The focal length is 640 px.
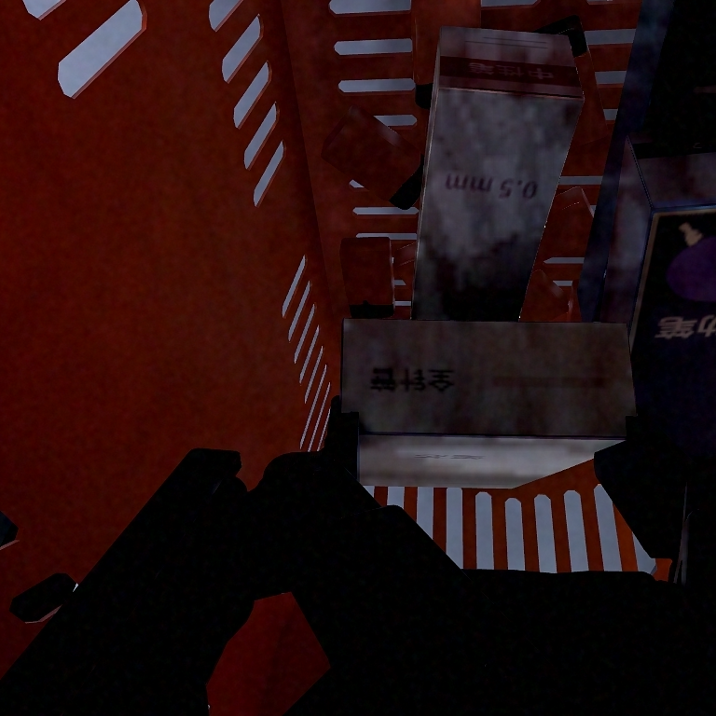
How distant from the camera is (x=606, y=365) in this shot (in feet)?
0.49

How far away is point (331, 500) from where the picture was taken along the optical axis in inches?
4.28

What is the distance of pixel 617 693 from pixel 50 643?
6.6cm

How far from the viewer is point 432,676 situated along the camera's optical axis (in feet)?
0.24

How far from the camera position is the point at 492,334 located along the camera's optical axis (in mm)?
154

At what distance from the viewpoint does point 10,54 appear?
0.11 metres

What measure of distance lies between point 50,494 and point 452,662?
0.10 meters

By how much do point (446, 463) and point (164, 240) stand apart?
0.341ft

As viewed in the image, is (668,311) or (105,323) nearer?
(105,323)

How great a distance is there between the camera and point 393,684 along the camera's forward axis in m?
0.08

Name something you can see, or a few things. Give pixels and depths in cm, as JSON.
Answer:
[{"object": "dark red block", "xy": [348, 152], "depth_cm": 24.6}, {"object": "box", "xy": [501, 418], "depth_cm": 14.8}]

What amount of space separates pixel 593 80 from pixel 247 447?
0.18 metres

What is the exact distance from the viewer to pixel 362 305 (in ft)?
1.01

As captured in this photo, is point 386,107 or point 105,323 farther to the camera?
point 386,107

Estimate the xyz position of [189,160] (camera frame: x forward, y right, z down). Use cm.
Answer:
(17.4, -4.6, -5.3)

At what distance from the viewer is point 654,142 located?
0.623 feet

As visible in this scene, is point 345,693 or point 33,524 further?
point 33,524

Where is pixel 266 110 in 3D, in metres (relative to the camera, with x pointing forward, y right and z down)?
(0.216, -0.031, -0.083)
